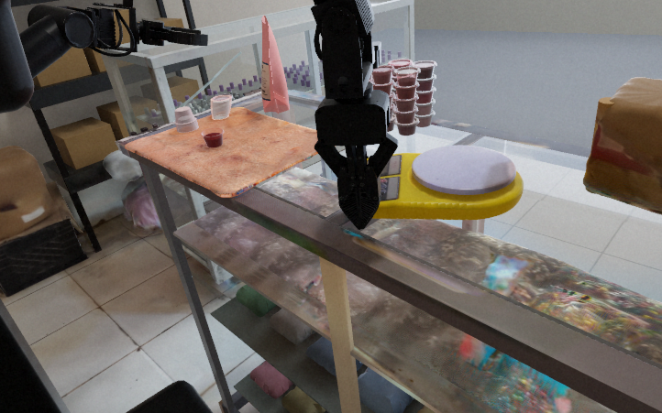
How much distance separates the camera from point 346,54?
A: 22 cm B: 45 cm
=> B
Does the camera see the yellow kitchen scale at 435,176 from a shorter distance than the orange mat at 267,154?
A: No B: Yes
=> B
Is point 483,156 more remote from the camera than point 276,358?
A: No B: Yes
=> A
